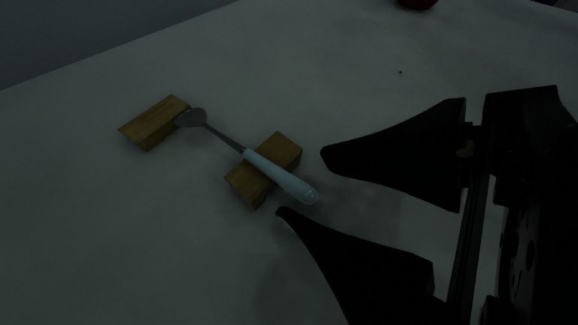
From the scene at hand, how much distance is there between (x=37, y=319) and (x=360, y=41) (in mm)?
442

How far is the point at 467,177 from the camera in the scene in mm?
71

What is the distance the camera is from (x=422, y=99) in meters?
0.216

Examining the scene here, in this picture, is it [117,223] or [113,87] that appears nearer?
[117,223]

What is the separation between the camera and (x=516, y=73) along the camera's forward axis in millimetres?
253

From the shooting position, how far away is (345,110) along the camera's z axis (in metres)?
0.201

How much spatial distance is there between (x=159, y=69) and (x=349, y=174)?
27.2 cm

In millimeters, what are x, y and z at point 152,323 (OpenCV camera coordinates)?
(-86, 102, 105)

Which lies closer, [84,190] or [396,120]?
[84,190]

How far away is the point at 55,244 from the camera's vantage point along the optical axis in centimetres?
12.3

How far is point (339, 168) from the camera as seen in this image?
0.116 meters

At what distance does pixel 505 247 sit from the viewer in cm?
6.3

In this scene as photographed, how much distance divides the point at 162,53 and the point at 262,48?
141 mm

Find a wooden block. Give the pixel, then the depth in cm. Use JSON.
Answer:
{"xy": [159, 121], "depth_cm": 16.1}

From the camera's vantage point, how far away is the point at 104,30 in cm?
24.0

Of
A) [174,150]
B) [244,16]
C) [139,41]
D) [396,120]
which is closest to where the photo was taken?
[174,150]

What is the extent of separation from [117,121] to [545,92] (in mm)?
308

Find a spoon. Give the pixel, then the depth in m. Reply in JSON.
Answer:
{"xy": [271, 171], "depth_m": 0.116}

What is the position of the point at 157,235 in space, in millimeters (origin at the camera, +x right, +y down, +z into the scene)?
(-101, 57, 129)
